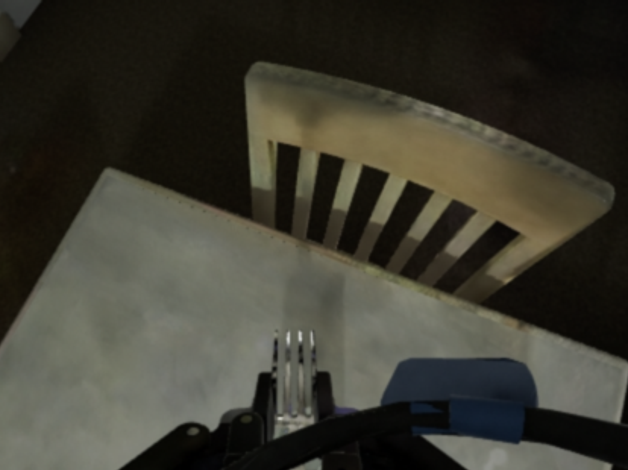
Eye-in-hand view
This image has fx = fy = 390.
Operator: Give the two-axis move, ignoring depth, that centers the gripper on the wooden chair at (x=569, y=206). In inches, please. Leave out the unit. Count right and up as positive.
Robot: 11.5, 2.8
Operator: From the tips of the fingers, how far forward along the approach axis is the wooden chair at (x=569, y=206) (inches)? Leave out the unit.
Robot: 10.0
